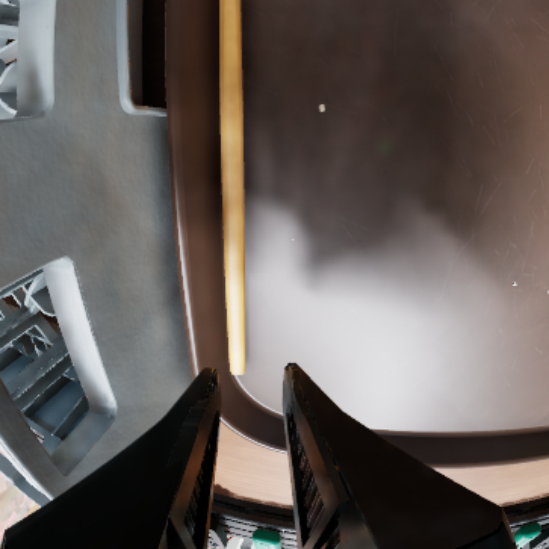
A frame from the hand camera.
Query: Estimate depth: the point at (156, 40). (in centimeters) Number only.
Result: 9.5
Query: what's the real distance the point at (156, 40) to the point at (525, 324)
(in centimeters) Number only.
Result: 19.0
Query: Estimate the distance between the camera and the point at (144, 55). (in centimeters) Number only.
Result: 9.8
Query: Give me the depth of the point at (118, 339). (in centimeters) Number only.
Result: 9.3
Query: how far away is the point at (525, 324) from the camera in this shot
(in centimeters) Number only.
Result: 10.7
